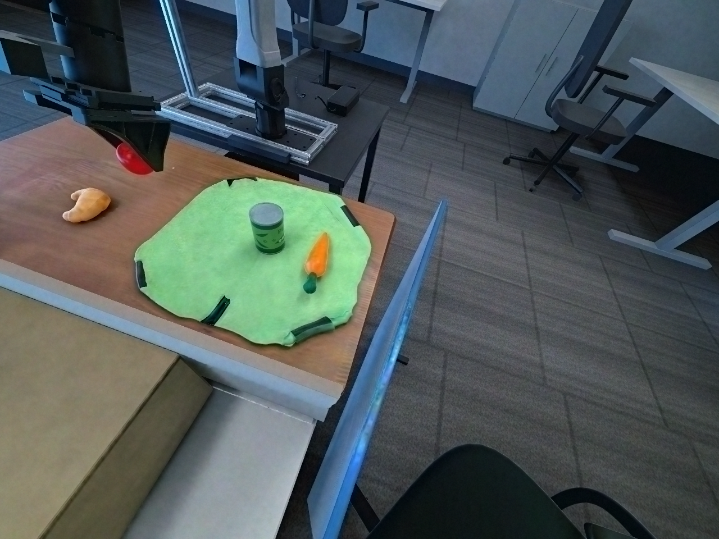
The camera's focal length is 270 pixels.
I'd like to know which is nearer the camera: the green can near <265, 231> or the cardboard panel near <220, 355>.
the cardboard panel

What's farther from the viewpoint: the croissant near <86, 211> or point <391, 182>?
point <391, 182>

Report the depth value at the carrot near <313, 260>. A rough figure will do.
36 centimetres

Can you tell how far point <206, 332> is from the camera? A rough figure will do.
31 centimetres

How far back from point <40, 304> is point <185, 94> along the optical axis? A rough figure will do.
39 centimetres

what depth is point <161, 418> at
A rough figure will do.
27 centimetres

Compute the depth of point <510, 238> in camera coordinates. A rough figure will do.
165 centimetres

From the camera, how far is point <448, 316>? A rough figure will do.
122 centimetres

